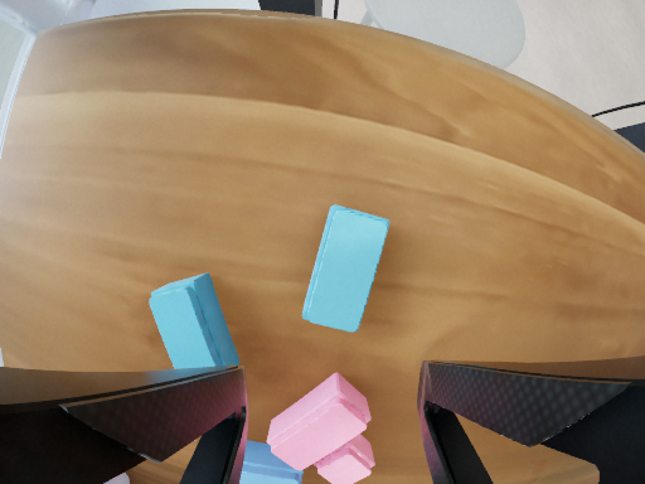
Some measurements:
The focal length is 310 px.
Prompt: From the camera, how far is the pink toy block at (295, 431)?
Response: 104 mm

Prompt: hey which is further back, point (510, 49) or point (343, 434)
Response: point (510, 49)

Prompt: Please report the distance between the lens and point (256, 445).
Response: 123 mm

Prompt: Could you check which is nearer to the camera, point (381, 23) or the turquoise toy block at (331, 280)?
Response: the turquoise toy block at (331, 280)

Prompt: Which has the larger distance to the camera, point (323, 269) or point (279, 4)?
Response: point (279, 4)

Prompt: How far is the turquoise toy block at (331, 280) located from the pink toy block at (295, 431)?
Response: 62 mm

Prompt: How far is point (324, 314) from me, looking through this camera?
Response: 99 mm

